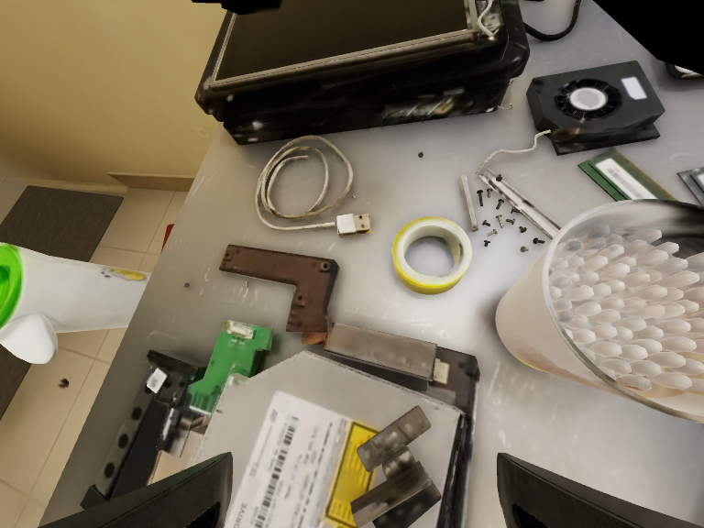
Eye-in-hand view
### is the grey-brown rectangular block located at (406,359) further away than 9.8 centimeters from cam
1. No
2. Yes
2.

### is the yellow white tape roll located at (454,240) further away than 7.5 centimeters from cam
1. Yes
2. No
1.

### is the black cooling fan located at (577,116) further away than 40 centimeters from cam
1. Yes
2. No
2.

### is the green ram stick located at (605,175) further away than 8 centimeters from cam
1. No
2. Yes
2.

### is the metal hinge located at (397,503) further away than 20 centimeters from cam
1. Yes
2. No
2.

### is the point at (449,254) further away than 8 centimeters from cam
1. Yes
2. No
1.

